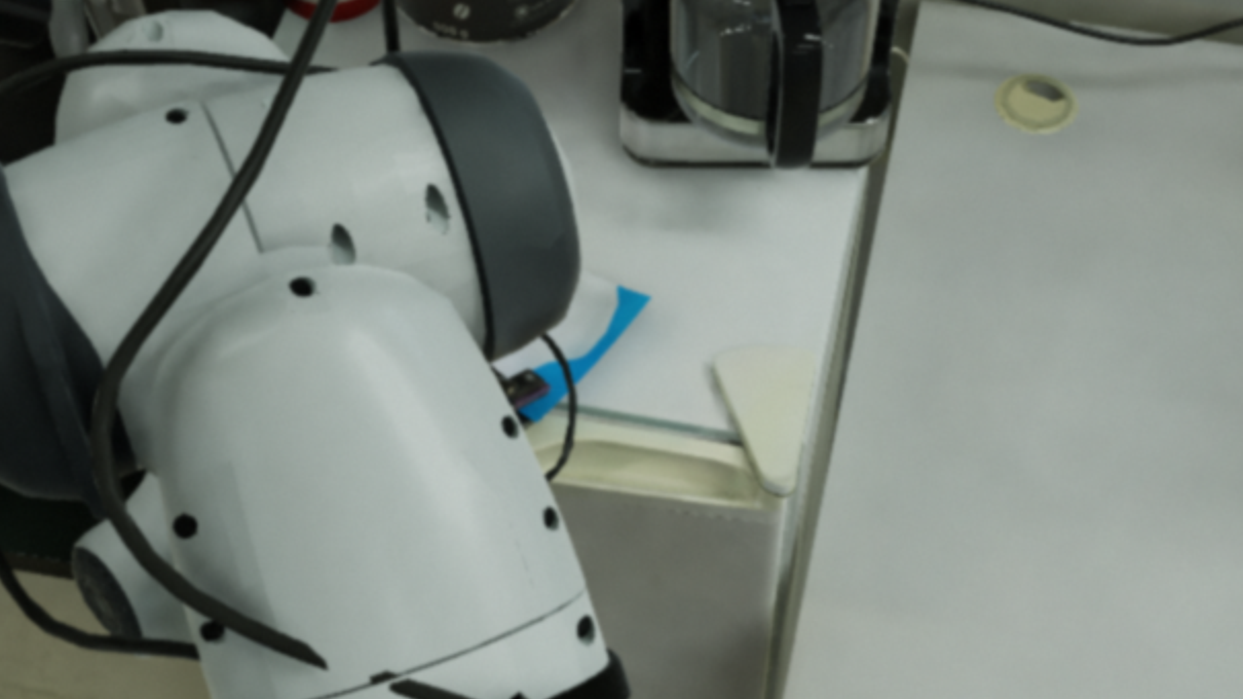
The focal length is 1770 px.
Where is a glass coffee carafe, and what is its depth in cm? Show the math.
Location: (767, 21)
Edge pixels: (669, 48), (873, 48)
Size in the image = 873 - 669 = 204 px
Real size: about 14.3 cm
Depth = focal length * real size / size in the image = 1770 * 14.3 / 204 = 124.1 cm
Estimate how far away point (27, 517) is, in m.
2.122
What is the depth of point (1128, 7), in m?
1.618
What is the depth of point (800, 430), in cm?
119.5
